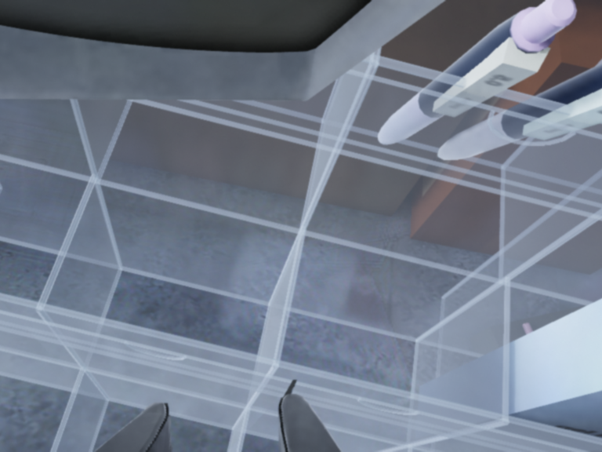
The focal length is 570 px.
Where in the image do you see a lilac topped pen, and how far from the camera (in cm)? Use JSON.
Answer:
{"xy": [507, 56], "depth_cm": 11.8}

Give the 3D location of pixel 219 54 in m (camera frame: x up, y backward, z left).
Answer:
(0.005, -0.017, 0.002)

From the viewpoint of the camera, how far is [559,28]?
0.11m

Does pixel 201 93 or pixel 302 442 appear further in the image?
pixel 302 442

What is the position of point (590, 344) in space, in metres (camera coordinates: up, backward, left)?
(-0.035, -0.172, -0.086)

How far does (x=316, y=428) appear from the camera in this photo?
3.42 inches

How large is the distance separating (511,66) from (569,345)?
10.3 centimetres

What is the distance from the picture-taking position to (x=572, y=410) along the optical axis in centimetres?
18.7

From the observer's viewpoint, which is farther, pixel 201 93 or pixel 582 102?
pixel 582 102

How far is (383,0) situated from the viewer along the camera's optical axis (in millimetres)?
17

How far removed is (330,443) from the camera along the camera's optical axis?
0.265ft

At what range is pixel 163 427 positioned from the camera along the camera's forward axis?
93 mm

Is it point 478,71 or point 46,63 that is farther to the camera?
point 478,71

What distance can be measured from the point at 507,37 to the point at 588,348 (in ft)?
0.33

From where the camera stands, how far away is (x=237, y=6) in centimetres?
2.2

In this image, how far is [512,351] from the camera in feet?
0.71

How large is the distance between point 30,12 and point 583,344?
18.6 centimetres
